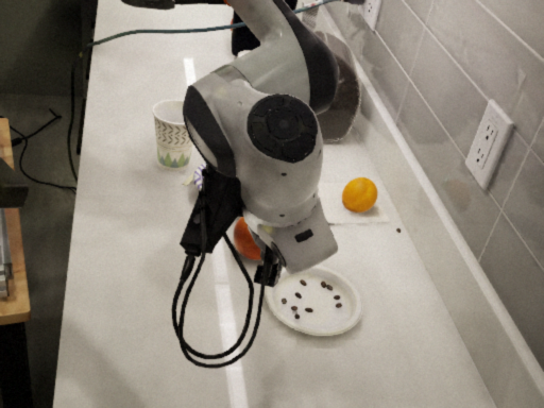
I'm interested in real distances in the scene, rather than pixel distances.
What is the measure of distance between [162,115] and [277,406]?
1.982 feet

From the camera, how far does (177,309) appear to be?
95.4 cm

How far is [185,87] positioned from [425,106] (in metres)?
0.590

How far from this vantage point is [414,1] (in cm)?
121.8

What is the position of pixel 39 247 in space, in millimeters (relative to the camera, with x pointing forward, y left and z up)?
(2256, 803, -149)

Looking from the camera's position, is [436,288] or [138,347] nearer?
[138,347]

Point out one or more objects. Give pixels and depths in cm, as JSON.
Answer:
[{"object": "white plate", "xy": [328, 319], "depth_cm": 98.2}, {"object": "orange fruit", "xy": [355, 198], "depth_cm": 118.6}]

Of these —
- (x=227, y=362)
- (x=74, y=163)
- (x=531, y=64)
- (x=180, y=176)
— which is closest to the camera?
(x=227, y=362)

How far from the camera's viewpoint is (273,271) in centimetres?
83.2

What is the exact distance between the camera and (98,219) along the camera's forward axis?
1.088 metres

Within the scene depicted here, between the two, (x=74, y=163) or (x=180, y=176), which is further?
(x=74, y=163)

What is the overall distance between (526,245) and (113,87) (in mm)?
960

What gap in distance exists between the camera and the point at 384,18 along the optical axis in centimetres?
136.3

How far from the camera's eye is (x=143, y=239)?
1065 mm

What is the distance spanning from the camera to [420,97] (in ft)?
3.895

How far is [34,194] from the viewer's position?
2476 mm

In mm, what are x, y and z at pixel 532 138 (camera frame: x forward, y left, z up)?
(858, -343, 86)

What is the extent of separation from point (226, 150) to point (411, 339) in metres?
0.476
